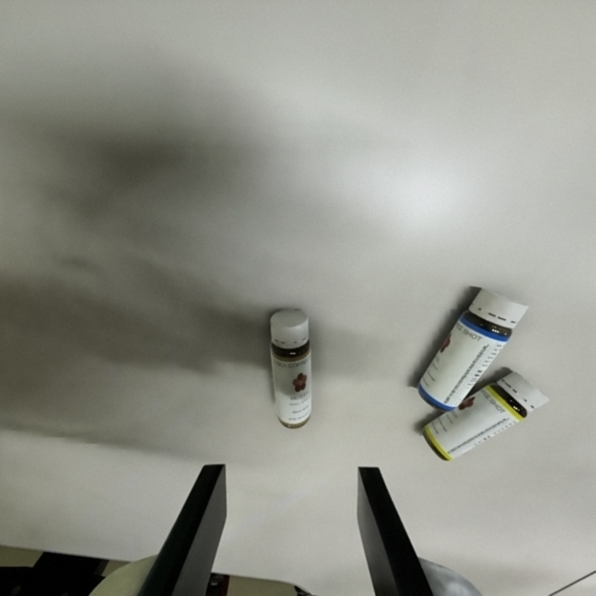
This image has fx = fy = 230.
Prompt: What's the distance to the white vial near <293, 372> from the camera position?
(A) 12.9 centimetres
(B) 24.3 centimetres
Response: A

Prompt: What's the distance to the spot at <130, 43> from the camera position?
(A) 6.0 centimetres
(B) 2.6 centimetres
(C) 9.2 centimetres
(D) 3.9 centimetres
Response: C

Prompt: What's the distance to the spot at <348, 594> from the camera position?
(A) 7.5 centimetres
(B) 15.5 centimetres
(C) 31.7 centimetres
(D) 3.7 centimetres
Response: C

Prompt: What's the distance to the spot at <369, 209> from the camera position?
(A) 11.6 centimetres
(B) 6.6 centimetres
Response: A

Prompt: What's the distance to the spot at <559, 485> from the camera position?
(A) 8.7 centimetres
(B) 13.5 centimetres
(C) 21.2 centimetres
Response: C

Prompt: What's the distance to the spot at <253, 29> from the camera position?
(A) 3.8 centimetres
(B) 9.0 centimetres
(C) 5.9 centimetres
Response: B

